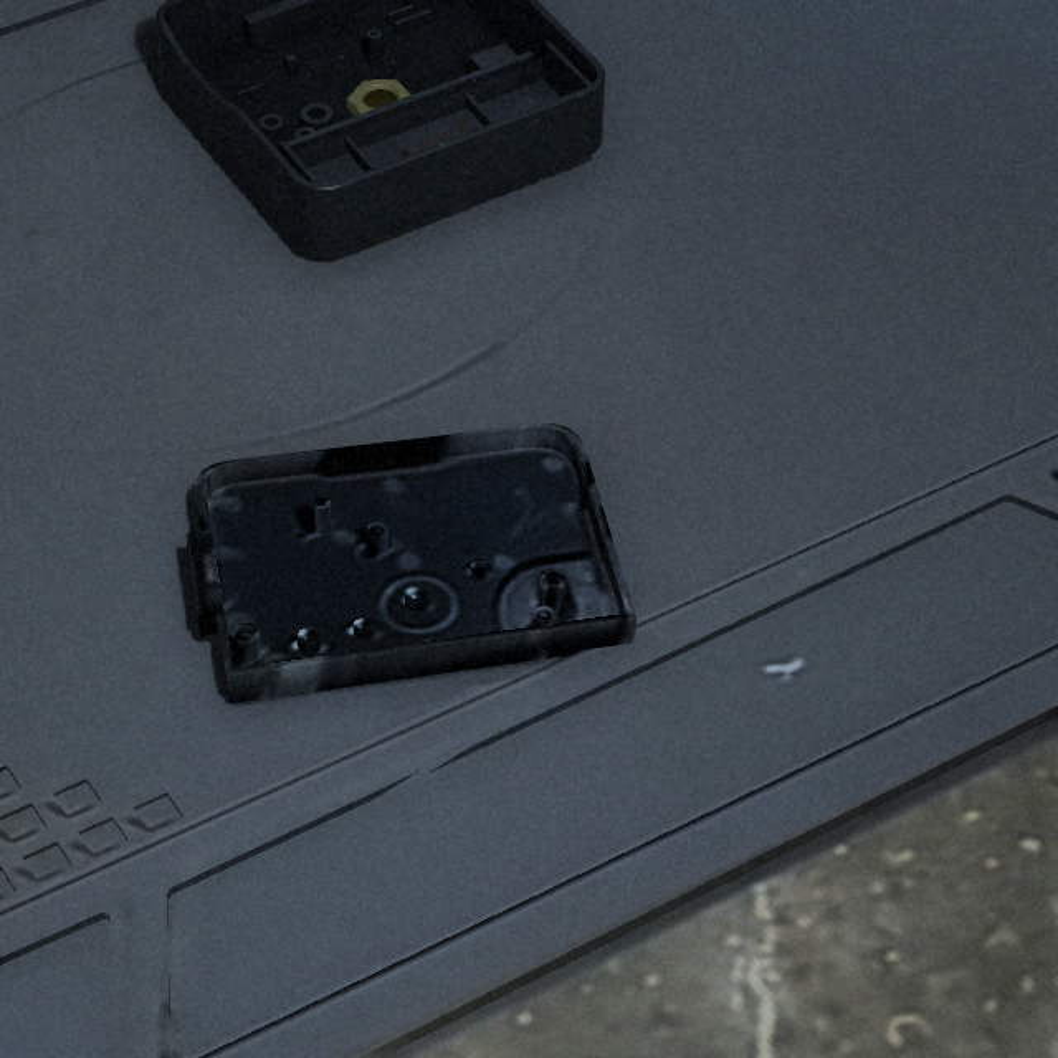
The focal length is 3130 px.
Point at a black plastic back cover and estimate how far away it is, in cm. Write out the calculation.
Location: (338, 539)
Edges: (193, 587), (609, 527)
Size in the image = sqrt((609 - 193)^2 + (587 - 527)^2) = 420 px
Real size: about 6.0 cm
Depth = focal length * real size / size in the image = 3130 * 6.0 / 420 = 44.7 cm
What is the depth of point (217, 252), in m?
0.496
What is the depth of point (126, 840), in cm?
41.5
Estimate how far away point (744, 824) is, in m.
0.415
